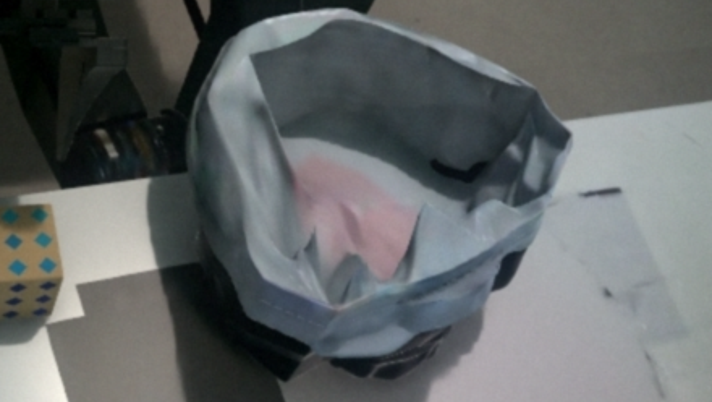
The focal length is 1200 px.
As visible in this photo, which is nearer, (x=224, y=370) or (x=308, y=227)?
(x=224, y=370)

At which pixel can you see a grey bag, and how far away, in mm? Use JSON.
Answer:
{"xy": [296, 180], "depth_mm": 927}

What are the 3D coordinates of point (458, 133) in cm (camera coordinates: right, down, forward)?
(8.6, -5.6, 100.3)

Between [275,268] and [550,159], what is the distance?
0.247m

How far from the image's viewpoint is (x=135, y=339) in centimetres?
84.9

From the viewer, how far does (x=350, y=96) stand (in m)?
1.023

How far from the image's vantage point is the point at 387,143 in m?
1.024

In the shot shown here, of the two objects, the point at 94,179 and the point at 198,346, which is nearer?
the point at 198,346

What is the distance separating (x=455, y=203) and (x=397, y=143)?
72 millimetres

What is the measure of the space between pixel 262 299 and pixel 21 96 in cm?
58.6

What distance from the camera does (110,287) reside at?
0.863 meters

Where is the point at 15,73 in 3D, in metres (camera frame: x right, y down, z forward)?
(-0.360, -0.134, 1.266)

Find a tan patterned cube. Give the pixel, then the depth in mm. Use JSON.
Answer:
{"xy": [16, 253], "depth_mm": 788}

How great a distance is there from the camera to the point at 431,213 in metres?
0.803

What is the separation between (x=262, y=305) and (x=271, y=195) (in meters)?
0.124

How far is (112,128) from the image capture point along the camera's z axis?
1.182 m

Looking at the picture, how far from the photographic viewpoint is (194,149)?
0.860m

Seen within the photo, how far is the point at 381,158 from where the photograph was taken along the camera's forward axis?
39.89 inches

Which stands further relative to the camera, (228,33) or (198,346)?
(228,33)
